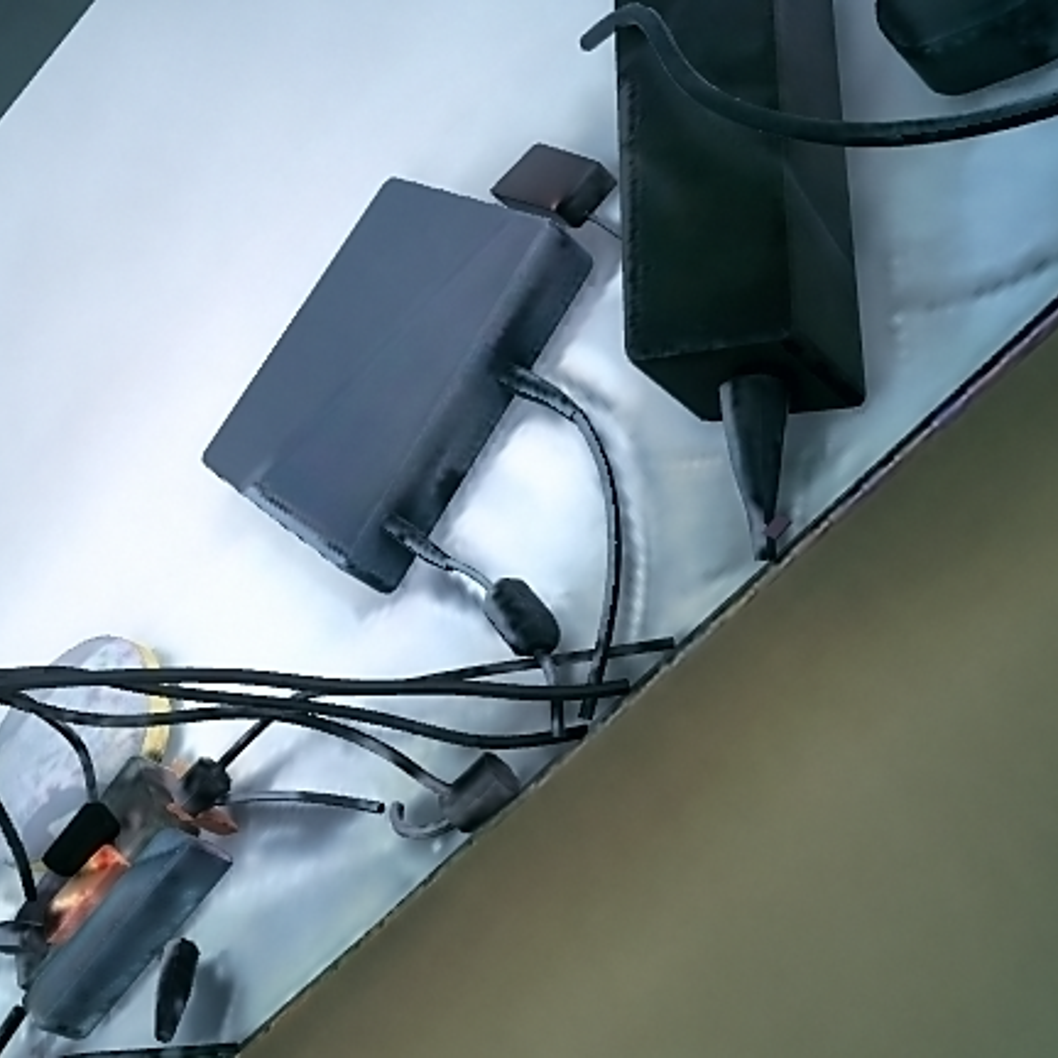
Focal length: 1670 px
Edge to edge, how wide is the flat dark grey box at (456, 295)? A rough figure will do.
~6in.
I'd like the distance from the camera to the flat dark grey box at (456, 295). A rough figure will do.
~25in.
